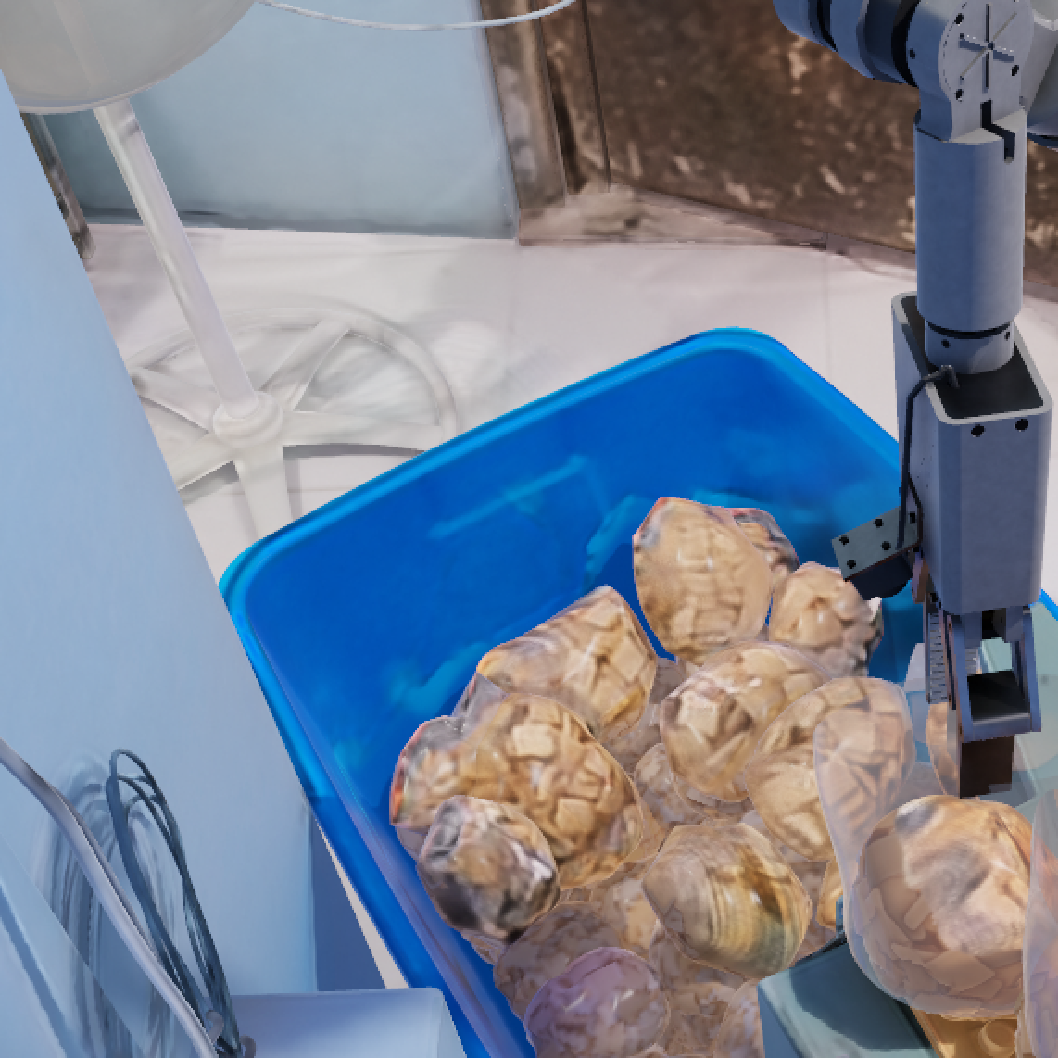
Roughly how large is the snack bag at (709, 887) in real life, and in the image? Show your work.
Real span ≈ 13.2 cm
Opposite edges: (654, 859), (803, 934)
Apparent span = √((803 − 654)² + (934 − 859)²) = 167 px
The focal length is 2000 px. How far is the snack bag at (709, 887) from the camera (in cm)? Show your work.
Distance = focal length × real span / apparent span = 2000 × 13.2 / 167 = 158.1 cm
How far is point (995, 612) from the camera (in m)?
0.820
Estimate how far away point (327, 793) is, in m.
1.520
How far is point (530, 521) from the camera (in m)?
1.818
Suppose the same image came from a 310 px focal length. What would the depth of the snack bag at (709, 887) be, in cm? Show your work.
Distance = focal length × real span / apparent span = 310 × 13.2 / 167 = 24.5 cm
